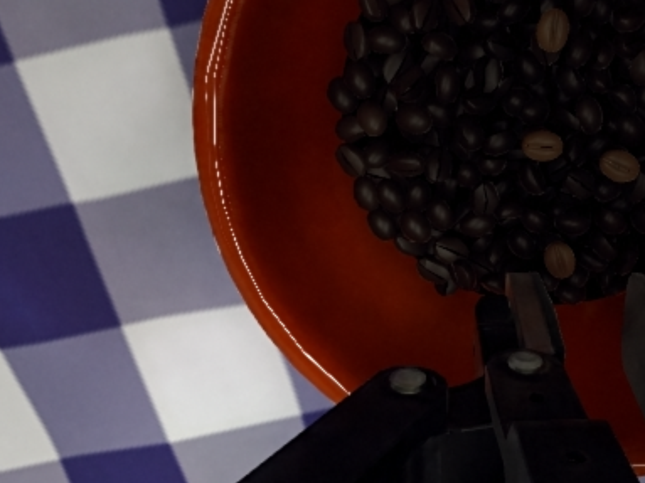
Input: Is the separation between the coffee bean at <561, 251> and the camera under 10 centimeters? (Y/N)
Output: N
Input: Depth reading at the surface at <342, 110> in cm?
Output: The surface at <342, 110> appears at a camera distance of 20.4 centimeters.
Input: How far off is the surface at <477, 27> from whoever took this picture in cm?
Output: The depth of the surface at <477, 27> is 19.5 centimeters.
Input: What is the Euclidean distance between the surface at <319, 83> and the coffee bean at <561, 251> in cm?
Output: The distance of the surface at <319, 83> from the coffee bean at <561, 251> is about 7.4 centimeters.
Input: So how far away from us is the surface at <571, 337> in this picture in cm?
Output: The estimated depth of the surface at <571, 337> from the camera is 21.5 centimeters.
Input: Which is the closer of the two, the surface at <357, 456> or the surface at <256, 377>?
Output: Comparing the surface at <357, 456> with the surface at <256, 377>, the nearer to the camera is the surface at <357, 456>.
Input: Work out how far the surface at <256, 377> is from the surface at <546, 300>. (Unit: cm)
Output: A string stretched from the surface at <256, 377> to the surface at <546, 300> would measure 12.7 centimeters.
